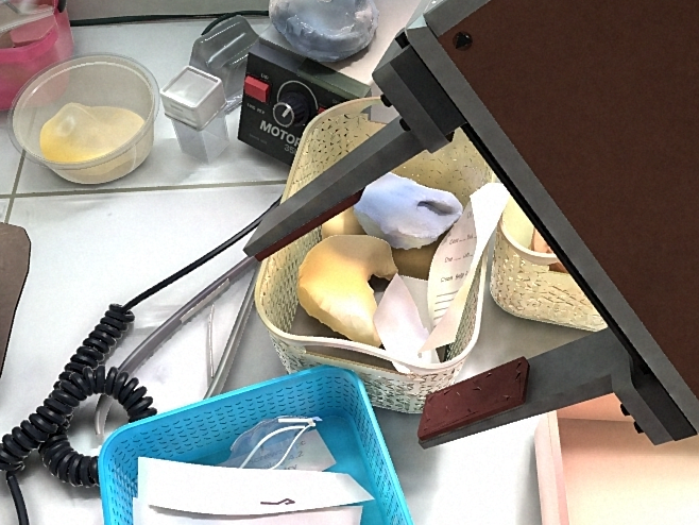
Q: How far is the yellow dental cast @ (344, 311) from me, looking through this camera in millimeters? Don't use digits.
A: Three hundred eighty-six millimetres
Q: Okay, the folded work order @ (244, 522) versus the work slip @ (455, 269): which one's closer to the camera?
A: The folded work order
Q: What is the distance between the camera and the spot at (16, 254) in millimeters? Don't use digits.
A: Four hundred eighty-one millimetres
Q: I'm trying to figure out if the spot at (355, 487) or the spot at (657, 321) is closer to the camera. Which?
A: The spot at (657, 321)
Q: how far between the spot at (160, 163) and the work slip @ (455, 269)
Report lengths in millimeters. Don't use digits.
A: Two hundred forty millimetres
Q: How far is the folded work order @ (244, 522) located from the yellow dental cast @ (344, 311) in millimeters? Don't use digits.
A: One hundred fourteen millimetres
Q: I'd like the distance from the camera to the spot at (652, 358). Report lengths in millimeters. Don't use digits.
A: Two hundred millimetres
